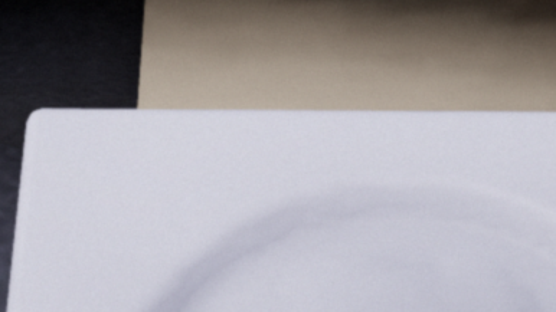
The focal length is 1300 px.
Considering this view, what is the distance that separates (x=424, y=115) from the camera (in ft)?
0.301

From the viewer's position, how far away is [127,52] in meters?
0.243

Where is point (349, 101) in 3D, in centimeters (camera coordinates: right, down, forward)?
(1.2, -0.9, 21.4)

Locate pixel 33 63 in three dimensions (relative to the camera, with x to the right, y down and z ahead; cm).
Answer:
(-4.5, -1.7, 24.3)

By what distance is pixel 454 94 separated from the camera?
215 millimetres

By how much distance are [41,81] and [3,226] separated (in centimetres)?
3.9

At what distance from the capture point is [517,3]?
226mm

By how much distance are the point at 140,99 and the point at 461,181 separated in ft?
0.427

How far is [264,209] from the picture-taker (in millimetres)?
88

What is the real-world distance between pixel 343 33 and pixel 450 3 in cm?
2.0

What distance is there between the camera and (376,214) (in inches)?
3.52

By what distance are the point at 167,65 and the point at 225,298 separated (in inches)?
5.30

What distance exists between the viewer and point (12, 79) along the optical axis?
0.793 feet

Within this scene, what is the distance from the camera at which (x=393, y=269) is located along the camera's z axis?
0.087 m

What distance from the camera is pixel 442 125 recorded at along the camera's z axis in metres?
0.091

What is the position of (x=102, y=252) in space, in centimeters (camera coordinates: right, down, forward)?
(-1.2, 0.6, 8.6)

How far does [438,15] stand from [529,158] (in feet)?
0.448
